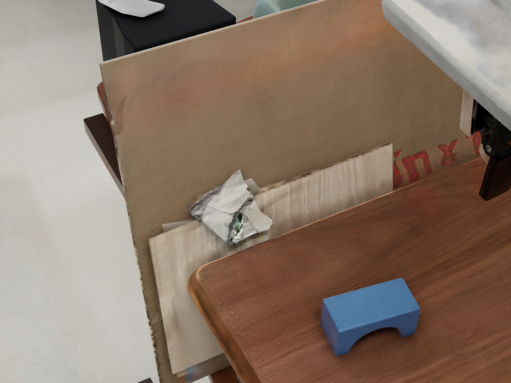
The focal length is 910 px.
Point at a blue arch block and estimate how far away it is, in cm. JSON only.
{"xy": [383, 299], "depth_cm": 62.4}
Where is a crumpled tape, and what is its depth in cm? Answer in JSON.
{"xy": [234, 227], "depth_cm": 68.9}
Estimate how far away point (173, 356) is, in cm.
73.7
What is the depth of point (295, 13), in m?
0.636
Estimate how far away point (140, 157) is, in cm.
63.5
